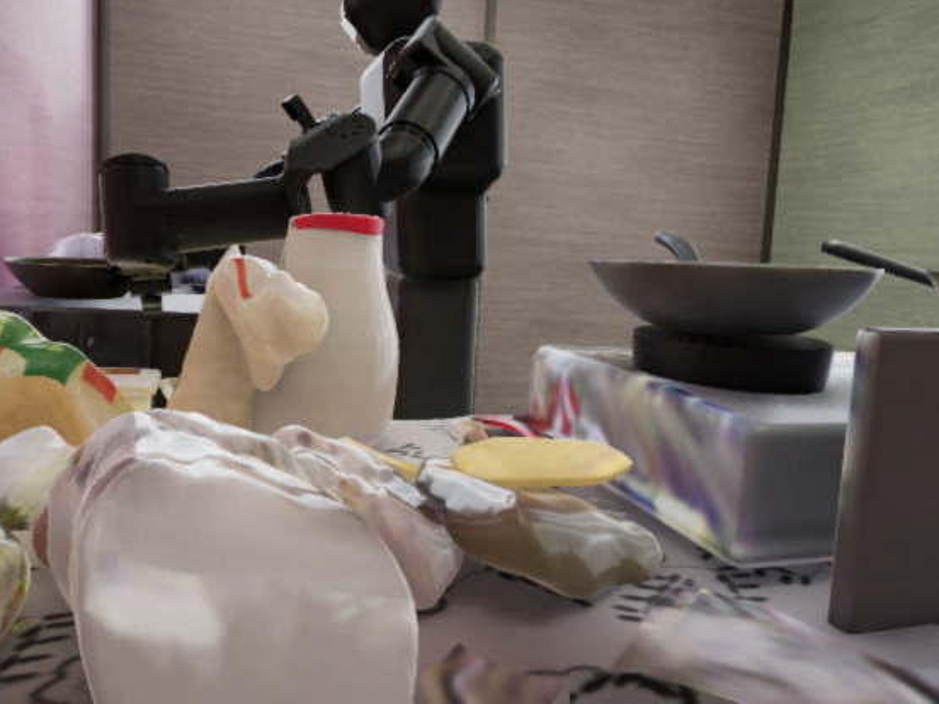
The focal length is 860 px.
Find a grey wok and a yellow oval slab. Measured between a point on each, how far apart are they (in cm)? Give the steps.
Grey wok: pixel (745, 288), depth ≈ 66.2 cm
Yellow oval slab: pixel (584, 470), depth ≈ 60.3 cm
Offset in the image plane ≈ 18.3 cm
Depth offset = 66.2 - 60.3 = 5.9 cm
Straight-line distance = sqrt(offset in the image plane^2 + depth offset^2) = sqrt(18.3^2 + 5.9^2) = 19.2 cm
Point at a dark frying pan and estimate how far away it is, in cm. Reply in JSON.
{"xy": [34, 278], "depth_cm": 146.8}
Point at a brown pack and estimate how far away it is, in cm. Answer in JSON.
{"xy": [550, 517], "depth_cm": 51.2}
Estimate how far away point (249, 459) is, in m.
0.489
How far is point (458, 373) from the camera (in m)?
1.481
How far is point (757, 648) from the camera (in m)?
0.475
